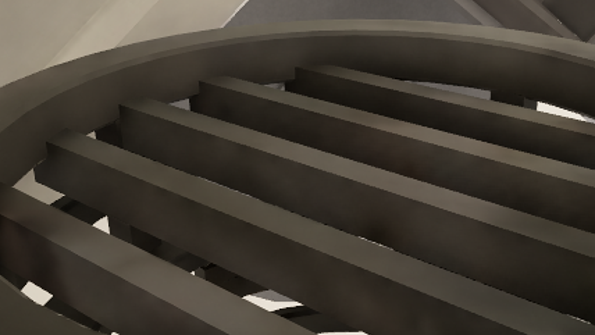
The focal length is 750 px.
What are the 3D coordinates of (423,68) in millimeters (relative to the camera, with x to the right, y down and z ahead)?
(15, -11, 86)

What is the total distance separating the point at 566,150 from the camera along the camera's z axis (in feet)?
0.23

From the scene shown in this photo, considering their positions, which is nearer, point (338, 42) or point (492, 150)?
point (492, 150)

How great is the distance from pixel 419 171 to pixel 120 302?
3.0 centimetres

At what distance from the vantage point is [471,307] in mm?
44

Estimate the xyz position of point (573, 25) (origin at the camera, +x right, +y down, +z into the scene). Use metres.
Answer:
(0.313, -0.161, 0.839)

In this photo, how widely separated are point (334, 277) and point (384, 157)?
0.073ft

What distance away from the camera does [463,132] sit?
7.6 centimetres

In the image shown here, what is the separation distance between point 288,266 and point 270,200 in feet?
0.05

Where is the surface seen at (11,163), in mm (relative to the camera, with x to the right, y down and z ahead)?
(-24, 0, 64)

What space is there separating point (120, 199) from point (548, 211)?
3.6cm

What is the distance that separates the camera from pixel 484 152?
64 mm

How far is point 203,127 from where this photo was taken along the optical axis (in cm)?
7.1

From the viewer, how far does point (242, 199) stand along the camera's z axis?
5.8 cm

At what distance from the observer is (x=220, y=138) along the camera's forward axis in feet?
0.23

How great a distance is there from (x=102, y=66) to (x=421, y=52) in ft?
0.12

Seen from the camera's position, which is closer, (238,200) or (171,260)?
(238,200)

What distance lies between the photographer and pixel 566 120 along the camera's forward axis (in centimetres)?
7.0

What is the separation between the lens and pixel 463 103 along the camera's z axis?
75 mm
